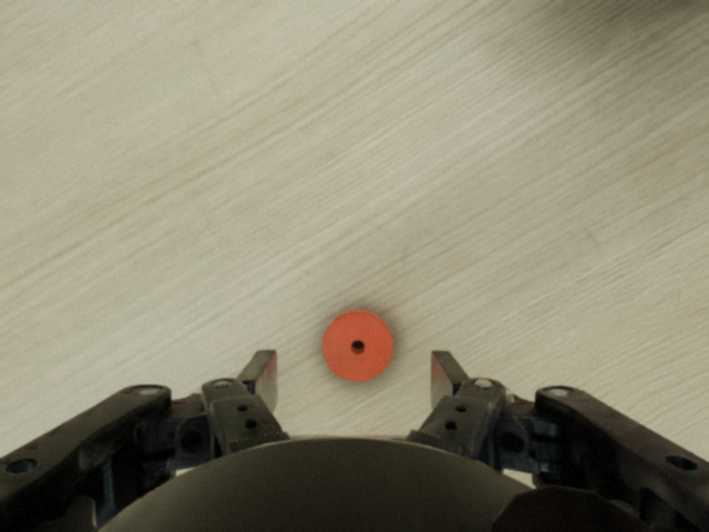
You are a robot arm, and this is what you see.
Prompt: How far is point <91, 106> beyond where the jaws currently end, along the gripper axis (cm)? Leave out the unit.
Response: 7.2

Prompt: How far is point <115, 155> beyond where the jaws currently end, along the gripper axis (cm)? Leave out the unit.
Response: 7.1

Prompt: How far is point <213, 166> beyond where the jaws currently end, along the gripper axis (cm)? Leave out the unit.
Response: 7.0

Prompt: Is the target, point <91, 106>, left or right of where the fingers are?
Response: left

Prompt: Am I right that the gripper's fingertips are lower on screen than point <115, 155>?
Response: yes

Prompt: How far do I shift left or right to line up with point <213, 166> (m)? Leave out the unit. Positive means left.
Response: 0.074

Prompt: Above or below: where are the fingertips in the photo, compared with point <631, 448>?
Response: above

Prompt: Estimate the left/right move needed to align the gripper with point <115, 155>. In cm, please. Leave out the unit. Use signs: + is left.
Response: 12.5

